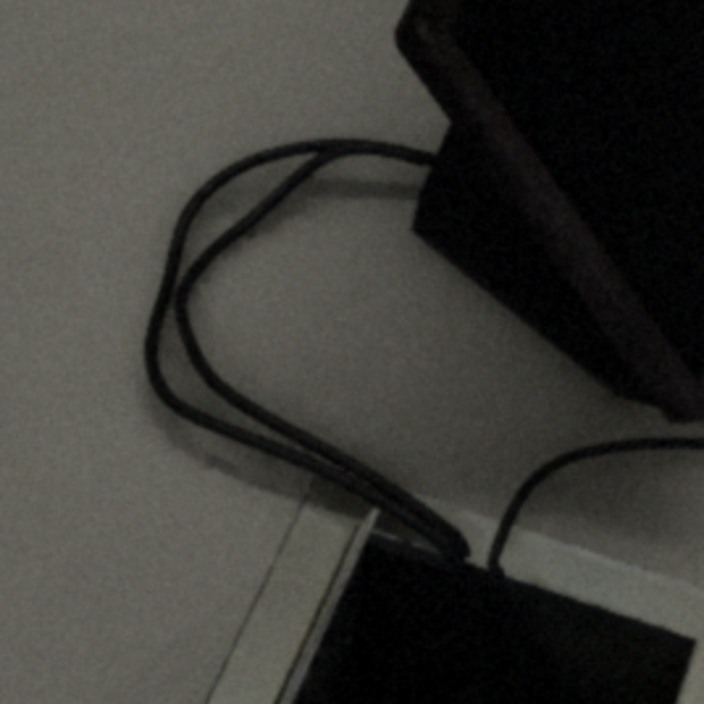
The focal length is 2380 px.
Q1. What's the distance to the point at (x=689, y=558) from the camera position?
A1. about 808mm

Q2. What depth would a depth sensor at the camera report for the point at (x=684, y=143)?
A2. about 802mm

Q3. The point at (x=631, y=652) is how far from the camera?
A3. about 805mm

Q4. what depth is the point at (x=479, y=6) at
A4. about 716mm

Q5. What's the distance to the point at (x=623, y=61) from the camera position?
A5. about 780mm

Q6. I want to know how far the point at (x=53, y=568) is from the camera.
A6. about 793mm

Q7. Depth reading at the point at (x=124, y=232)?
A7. about 893mm

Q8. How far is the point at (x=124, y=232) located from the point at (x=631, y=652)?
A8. about 247mm

